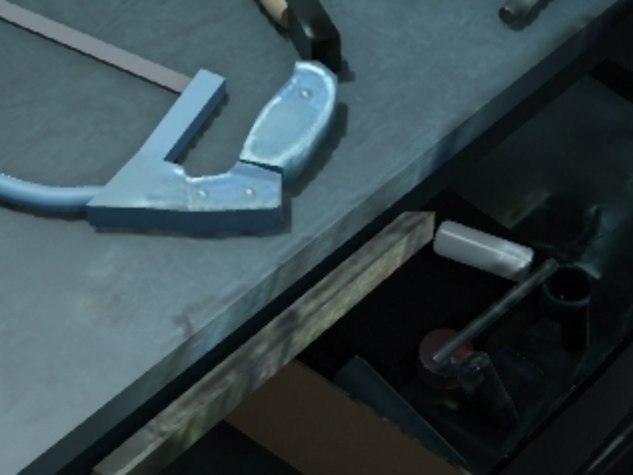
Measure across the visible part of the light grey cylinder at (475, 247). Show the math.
Real size ≈ 8.4 cm
Endpoints: (435, 234), (531, 267)
Apparent size = sqrt((531 - 435)^2 + (267 - 234)^2) = 102 px
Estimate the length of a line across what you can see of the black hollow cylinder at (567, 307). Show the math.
Real size ≈ 4.1 cm
Endpoints: (539, 305), (588, 309)
Apparent size = sqrt((588 - 539)^2 + (309 - 305)^2) = 49 px
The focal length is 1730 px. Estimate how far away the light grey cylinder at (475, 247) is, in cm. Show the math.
Distance from the camera = focal length * real size / apparent size = 1730 * 8.4 / 102 = 142.5 cm
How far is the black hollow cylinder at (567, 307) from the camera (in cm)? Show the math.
Distance from the camera = focal length * real size / apparent size = 1730 * 4.1 / 49 = 144.8 cm
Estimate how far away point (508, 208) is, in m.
1.560
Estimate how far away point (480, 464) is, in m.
1.387
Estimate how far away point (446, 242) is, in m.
1.451
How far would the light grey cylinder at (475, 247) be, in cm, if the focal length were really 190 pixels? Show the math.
Distance from the camera = focal length * real size / apparent size = 190 * 8.4 / 102 = 15.6 cm
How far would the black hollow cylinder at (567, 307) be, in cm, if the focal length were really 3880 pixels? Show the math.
Distance from the camera = focal length * real size / apparent size = 3880 * 4.1 / 49 = 324.7 cm
